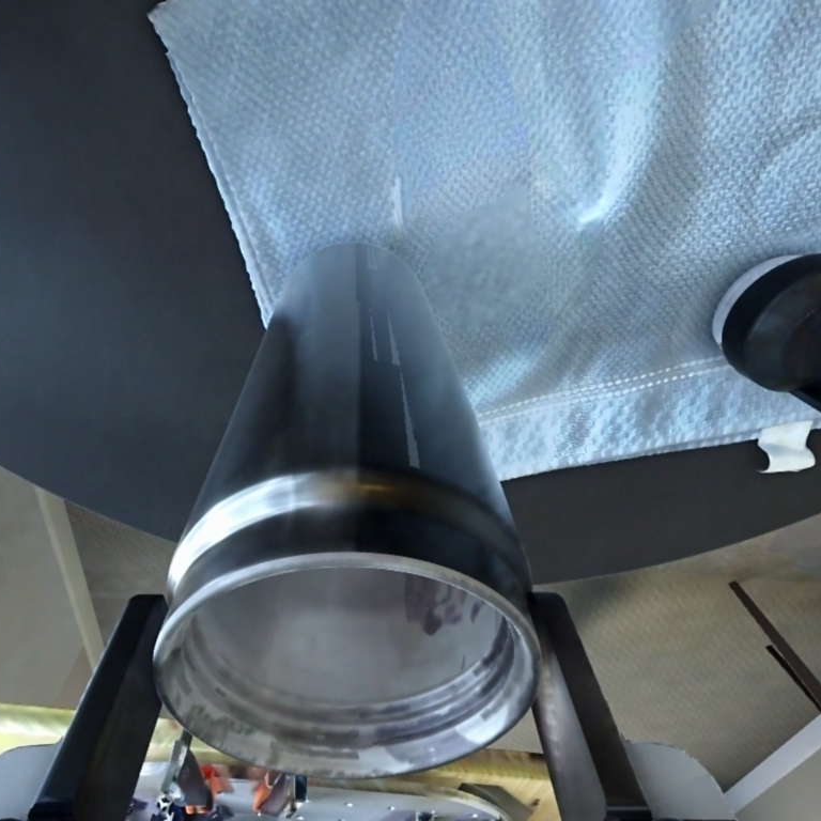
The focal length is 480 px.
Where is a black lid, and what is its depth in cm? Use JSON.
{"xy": [806, 346], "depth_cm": 26.0}
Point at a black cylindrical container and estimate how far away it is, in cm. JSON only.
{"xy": [288, 550], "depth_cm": 7.6}
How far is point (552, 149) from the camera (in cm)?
25.2
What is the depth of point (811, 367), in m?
0.27
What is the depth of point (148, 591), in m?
1.61
